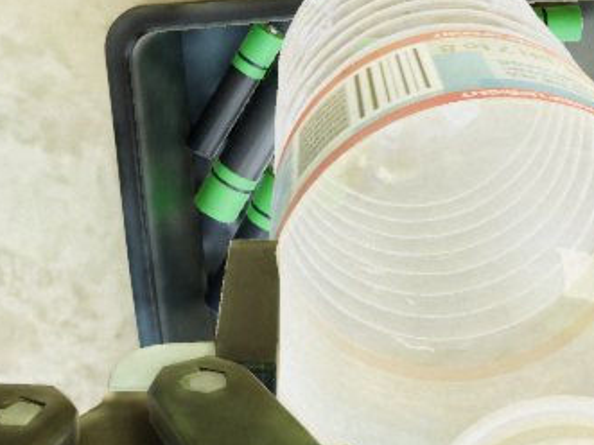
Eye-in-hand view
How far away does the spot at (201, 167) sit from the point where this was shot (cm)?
Around 36.7 cm
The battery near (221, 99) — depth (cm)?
Around 34.9 cm
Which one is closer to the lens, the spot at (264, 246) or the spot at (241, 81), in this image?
The spot at (264, 246)
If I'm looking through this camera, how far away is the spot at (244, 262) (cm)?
Around 15.5 cm
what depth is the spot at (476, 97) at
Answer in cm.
Around 15.5 cm
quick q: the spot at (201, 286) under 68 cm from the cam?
Yes
